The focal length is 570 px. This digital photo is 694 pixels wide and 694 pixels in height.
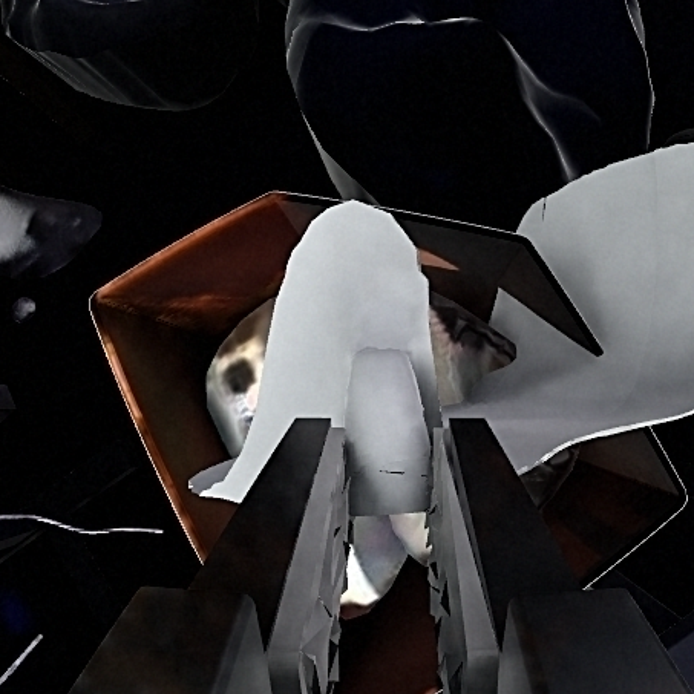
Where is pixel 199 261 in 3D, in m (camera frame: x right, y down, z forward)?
(-0.084, -0.049, 0.317)

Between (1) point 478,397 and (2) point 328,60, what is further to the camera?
(2) point 328,60

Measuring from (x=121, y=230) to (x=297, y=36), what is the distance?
0.578 metres

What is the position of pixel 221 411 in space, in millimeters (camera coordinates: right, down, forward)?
(-84, 42, 373)

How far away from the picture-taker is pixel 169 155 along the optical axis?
89.6 centimetres

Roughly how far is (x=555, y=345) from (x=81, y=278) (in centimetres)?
82.1

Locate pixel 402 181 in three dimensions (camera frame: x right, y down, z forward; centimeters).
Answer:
(4.1, -13.1, 43.9)

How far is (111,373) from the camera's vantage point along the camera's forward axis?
863 mm

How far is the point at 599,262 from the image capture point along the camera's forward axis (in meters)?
0.300

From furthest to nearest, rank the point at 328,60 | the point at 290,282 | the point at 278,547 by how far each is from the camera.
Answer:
the point at 328,60 → the point at 290,282 → the point at 278,547

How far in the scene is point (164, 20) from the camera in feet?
1.855

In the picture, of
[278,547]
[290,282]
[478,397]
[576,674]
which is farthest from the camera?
[478,397]

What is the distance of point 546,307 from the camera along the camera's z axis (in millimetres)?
298

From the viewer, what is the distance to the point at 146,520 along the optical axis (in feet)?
2.730

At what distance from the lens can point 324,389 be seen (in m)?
0.101

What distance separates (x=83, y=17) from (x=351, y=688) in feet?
2.281

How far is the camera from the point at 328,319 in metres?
0.107

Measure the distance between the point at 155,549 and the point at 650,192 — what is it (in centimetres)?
82.4

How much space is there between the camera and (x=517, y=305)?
13.52 inches

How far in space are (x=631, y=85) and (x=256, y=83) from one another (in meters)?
0.670

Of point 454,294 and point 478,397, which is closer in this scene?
point 478,397

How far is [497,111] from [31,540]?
92.8 cm

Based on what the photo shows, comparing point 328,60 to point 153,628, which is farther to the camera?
point 328,60
